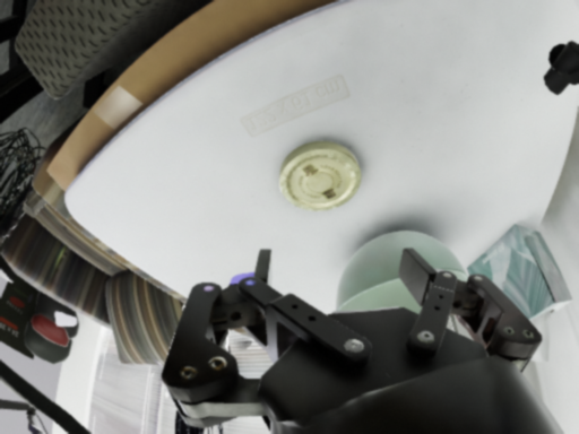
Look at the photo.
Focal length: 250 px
Estimate how far from the lens the spot at <412, 98> is. Roughly is fine.

15cm from the camera.

Camera distance of the gold jar lid @ <300, 174>? Roughly is fine.

I'd estimate 19cm.

What's the 3D distance the gold jar lid @ <300, 174> to the spot at <459, 14>? Roughly is fine.

Straight line: 17cm.

Is the spot at <439, 20> further away from the camera than the spot at <191, 19>?

no

Please compare the spot at <351, 54> and the spot at <269, 305> and say which is nearer to the camera.

Going with the spot at <269, 305>.

Find the depth of the spot at <347, 66>. Roughly is fine.

About 14cm.

